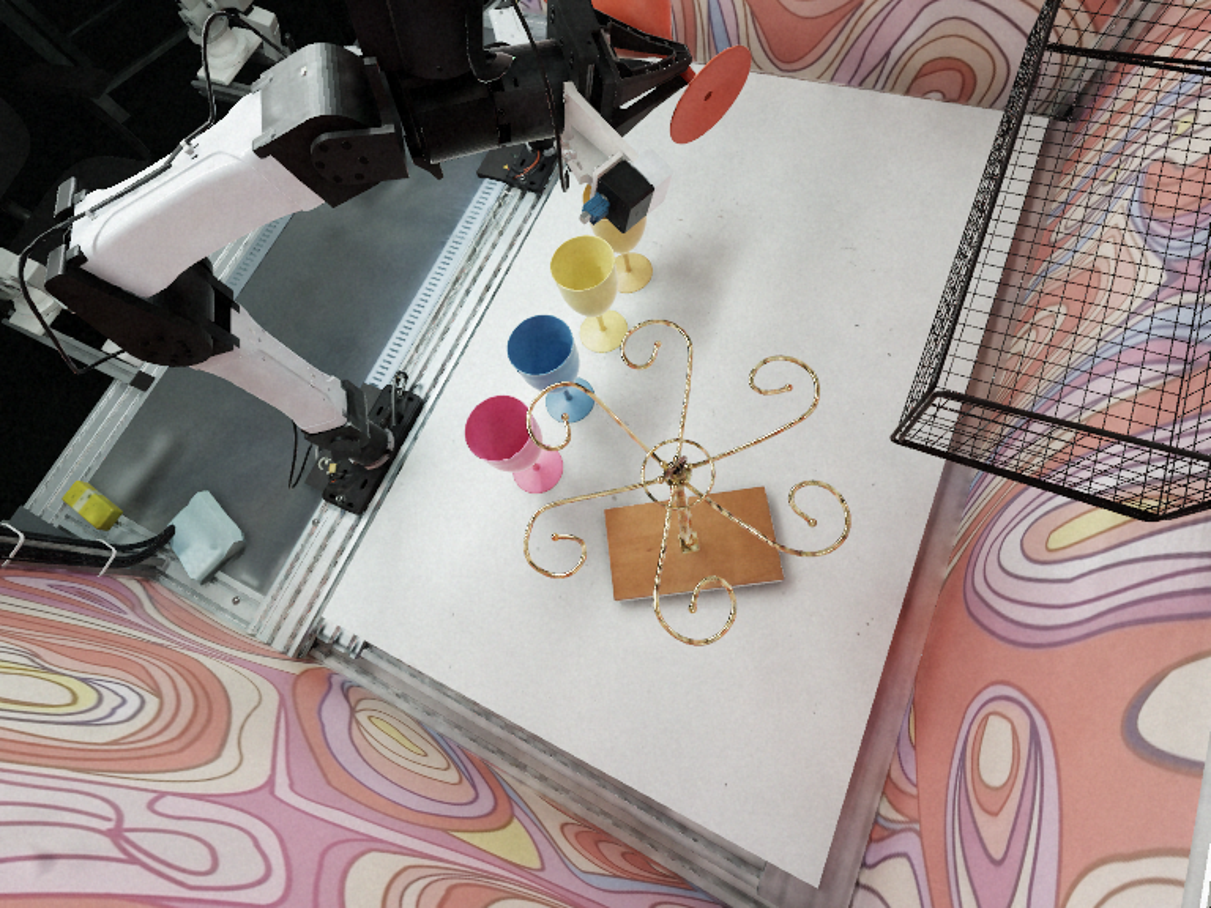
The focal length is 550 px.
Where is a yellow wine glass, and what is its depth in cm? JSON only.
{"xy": [573, 259], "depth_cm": 72.8}
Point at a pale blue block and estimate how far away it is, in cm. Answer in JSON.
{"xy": [196, 528], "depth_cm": 83.5}
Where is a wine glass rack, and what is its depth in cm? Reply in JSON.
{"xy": [740, 550], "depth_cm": 68.3}
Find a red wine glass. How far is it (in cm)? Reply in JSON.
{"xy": [696, 119], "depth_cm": 42.1}
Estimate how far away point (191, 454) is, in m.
0.897
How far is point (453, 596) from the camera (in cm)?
74.7
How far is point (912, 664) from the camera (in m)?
0.646
